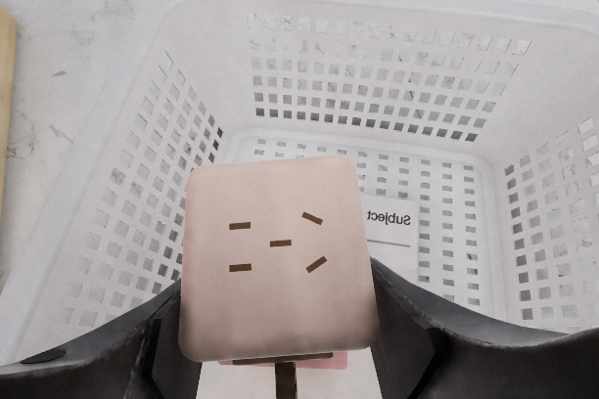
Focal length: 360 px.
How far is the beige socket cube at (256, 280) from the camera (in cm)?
10.4
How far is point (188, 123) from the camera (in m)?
0.225
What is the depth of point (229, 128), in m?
0.274
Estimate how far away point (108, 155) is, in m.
0.166
